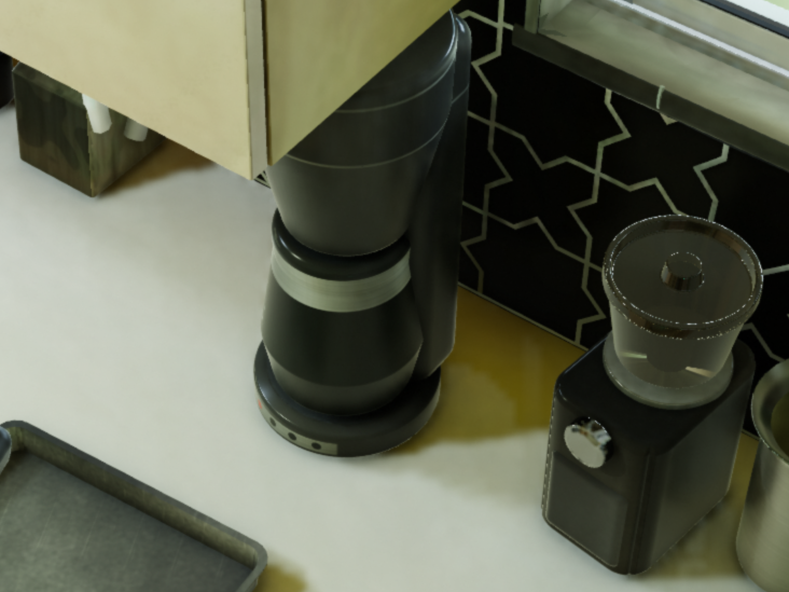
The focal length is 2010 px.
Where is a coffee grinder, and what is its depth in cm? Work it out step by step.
Location: (620, 487)
Edge pixels: (612, 571), (690, 215)
Span in the image = sqrt((690 - 612)^2 + (571 - 215)^2) = 364 px
True span ≈ 30.3 cm
Distance from the camera = focal length * true span / span in the image = 2010 * 30.3 / 364 = 167.3 cm
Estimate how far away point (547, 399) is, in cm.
180.7
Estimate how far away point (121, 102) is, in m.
1.391
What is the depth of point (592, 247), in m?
1.756
